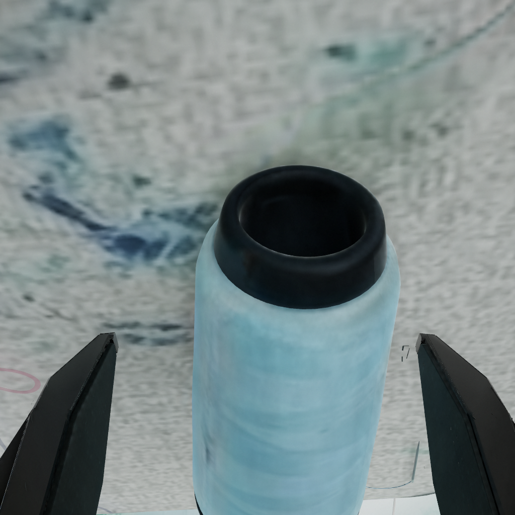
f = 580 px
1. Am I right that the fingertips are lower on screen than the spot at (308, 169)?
Yes.
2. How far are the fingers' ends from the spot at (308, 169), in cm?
Something like 4.5cm.
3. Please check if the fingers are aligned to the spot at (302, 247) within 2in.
yes
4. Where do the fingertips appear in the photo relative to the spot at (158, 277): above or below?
In the photo, the fingertips are below the spot at (158, 277).
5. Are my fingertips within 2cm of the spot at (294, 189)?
no
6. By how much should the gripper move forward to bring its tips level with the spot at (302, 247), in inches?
About 0.2in, forward only.
